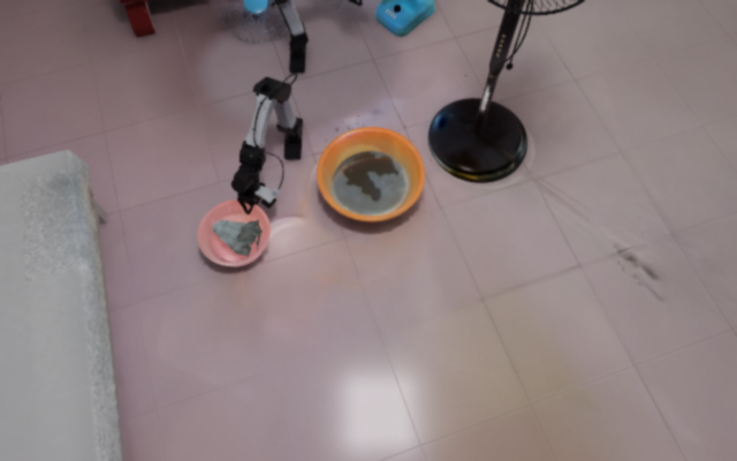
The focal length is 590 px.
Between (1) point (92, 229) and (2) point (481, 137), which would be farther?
(2) point (481, 137)

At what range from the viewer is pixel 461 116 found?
8.125ft

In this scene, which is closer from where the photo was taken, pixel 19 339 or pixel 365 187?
pixel 19 339

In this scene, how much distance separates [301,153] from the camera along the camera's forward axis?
2.436m

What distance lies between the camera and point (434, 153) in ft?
7.988

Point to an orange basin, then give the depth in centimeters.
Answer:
(367,159), 240.8 centimeters

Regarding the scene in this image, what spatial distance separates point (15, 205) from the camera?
1.875 m

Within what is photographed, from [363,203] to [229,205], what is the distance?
20.27 inches

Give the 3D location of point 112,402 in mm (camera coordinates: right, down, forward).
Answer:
(-733, 493, 1696)

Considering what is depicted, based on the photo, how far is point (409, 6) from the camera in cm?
274.7

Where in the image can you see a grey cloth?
(241, 232)

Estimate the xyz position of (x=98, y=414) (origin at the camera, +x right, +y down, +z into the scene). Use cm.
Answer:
(-73.4, 49.9, 161.1)

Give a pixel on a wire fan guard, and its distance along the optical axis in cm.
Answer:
[261, 5], 267.8 cm

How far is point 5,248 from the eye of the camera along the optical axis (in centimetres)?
181.0

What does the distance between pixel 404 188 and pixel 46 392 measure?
1.400 meters

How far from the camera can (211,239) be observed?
2278 mm

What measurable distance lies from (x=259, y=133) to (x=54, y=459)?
3.787 ft

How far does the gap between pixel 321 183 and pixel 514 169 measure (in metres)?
0.789

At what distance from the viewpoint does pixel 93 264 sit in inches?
73.26
